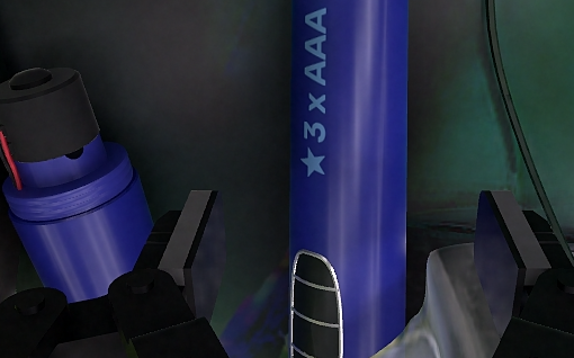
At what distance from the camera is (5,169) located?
226mm

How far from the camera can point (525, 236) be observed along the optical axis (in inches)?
5.56

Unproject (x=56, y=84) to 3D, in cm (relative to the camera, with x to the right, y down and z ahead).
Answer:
(-6.4, -2.6, 19.7)

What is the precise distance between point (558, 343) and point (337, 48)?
102 mm

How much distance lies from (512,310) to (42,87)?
0.14 metres

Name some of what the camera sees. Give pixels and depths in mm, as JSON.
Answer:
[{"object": "large blue tube", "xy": [333, 305], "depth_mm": 202}]

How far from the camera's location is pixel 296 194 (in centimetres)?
20.1

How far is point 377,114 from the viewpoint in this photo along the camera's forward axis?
185mm

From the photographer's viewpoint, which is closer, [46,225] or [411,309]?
[46,225]

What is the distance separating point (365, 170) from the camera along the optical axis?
189 mm

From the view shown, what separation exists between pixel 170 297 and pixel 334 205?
0.08 metres

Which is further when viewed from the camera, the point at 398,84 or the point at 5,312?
the point at 398,84

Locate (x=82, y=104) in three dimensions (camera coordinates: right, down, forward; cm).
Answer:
(-5.9, -2.2, 20.4)

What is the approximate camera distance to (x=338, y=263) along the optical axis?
0.648 feet

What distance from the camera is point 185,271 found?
0.14 meters

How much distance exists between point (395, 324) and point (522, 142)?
73 millimetres

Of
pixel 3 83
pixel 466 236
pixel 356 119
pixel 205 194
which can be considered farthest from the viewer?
pixel 466 236

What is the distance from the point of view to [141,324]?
11.8cm
